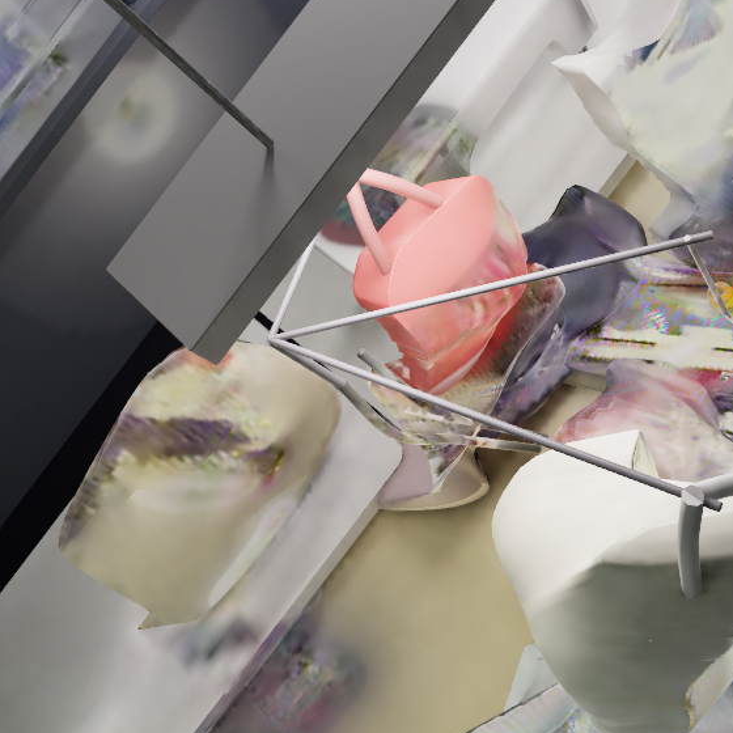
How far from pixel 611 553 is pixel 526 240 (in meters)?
0.737

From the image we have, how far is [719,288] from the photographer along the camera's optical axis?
4.780ft

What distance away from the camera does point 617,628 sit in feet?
3.220

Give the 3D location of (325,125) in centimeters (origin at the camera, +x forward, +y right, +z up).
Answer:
(78.3, -3.3, 19.3)

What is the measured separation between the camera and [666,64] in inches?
49.75

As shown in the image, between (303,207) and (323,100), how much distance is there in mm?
96

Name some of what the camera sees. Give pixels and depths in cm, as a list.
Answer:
- beige food package [257, 454]: 156.4 cm

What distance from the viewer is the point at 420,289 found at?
3.940 ft

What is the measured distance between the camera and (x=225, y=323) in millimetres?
782

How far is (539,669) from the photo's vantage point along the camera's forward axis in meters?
1.520

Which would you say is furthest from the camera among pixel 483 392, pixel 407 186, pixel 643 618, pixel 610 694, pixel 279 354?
pixel 279 354

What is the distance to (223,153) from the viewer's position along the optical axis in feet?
2.717

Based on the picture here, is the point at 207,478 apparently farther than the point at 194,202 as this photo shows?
Yes

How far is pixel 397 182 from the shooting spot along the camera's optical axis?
1.114 metres

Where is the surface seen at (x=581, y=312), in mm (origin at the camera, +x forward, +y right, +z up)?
(1548, 332, 86)

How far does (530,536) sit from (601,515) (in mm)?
104

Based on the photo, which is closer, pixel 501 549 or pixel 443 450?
pixel 501 549

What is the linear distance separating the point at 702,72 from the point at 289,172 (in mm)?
751
